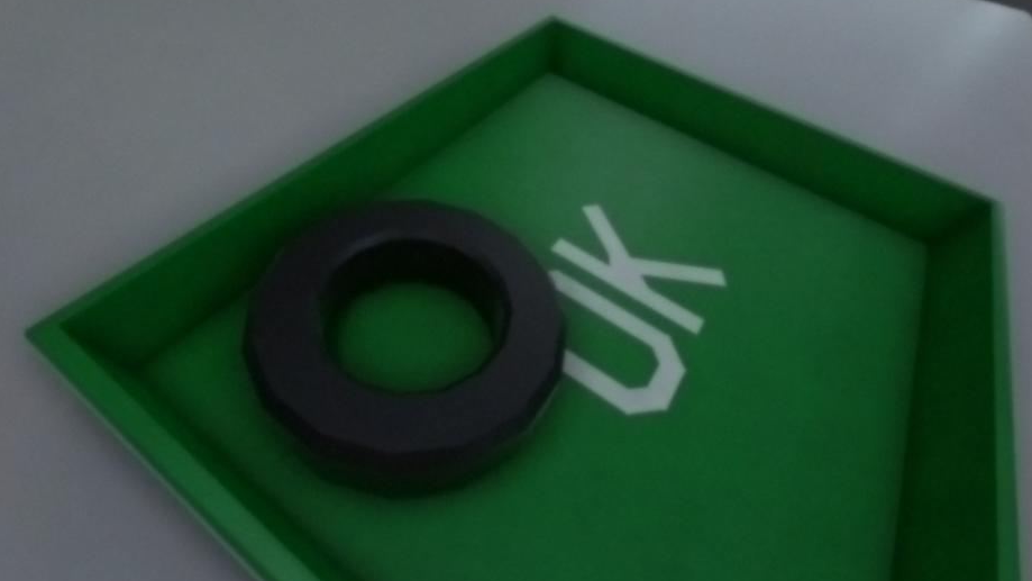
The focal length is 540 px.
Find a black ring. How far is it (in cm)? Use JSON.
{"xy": [302, 372], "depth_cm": 6.2}
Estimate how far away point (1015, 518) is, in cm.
6.1
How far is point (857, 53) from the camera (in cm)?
18.4
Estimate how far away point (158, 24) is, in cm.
14.1
